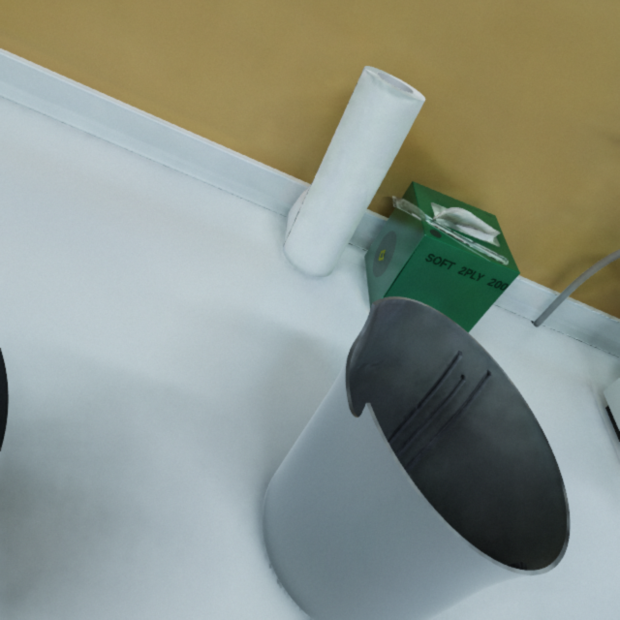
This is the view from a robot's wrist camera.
1. Give your best guess for how wide the white paper roll located at (379,112) is. Answer in centimeters. Roughly is fine. Number only.
6
2. In the actual world, the grey bin located at (349,535) is how far from the white paper roll located at (379,112)? Answer in centimeters. Roughly is fine. Number only.
36
3. How long do you think the white paper roll located at (379,112) is? Answer in centimeters. Roughly is fine. Number only.
22
4. From the camera, how far is the white paper roll located at (379,112)? Answer in centimeters. Roughly is fine. Number only.
51
